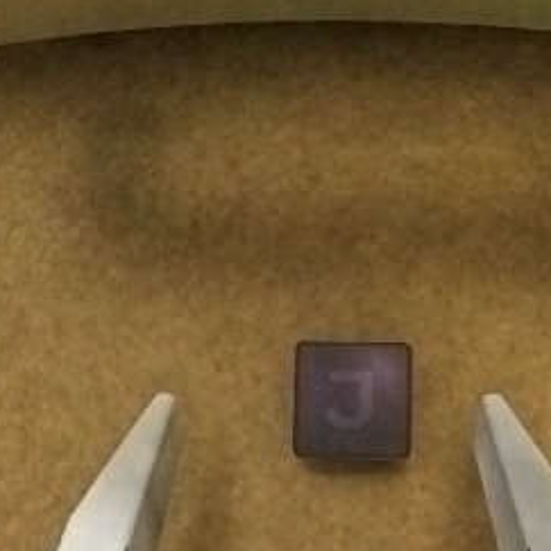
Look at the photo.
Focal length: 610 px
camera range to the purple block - 158 mm
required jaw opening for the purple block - 32 mm
